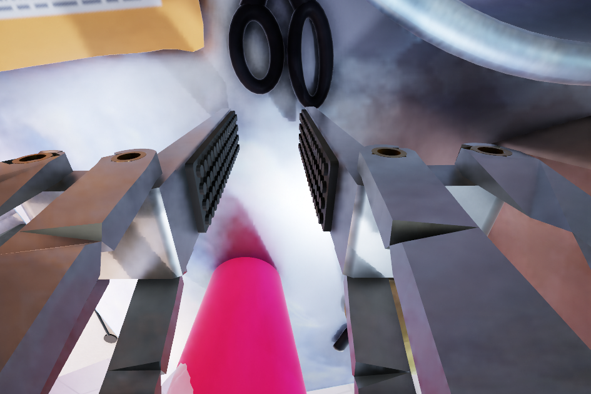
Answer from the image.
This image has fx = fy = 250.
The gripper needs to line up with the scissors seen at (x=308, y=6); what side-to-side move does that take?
18 millimetres right
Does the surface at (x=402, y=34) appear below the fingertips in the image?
no
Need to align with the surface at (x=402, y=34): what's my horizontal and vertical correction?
68 millimetres right; 42 millimetres up
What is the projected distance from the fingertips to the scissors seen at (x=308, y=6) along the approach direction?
17 millimetres
